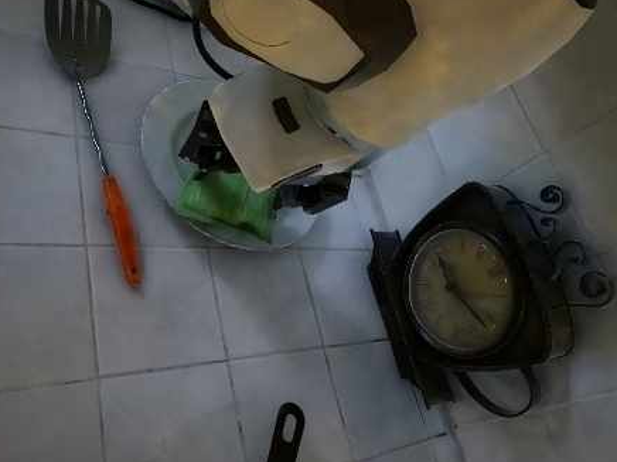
Prompt: Depth reading at the black kitchen utensil located at (286, 457)? Don't use digits.
Response: Three hundred ninety-three millimetres

Prompt: Need to know if the point at (374, 287) is further from the camera than the point at (331, 442).
Response: Yes

Prompt: The black clock located at (484, 238) or the point at (493, 21), which one's closer?
Response: The point at (493, 21)

Prompt: Checking: how far is the spatula located at (89, 65) from my camera right now? Don't use digits.
Response: Five hundred millimetres

Prompt: Please give distance of the black clock located at (484, 238) from the spatula located at (89, 65). Don't use digits.
Response: Four hundred twenty-seven millimetres

Prompt: Say which is more distant from the camera: the point at (534, 112) or the point at (551, 51).
Response: The point at (534, 112)

Prompt: Depth to the point at (395, 166), please. Don't use digits.
Response: Six hundred forty-eight millimetres

